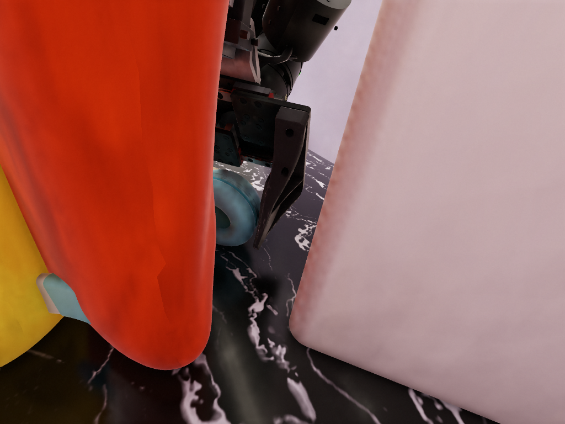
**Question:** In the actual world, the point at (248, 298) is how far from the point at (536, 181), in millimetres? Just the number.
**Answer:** 190

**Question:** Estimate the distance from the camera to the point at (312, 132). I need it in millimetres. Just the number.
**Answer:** 742

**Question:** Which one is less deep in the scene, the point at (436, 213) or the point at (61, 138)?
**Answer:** point at (61, 138)

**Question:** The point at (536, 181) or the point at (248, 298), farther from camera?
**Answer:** point at (248, 298)

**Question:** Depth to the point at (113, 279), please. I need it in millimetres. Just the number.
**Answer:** 102

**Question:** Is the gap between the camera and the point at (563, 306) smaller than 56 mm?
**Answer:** nope

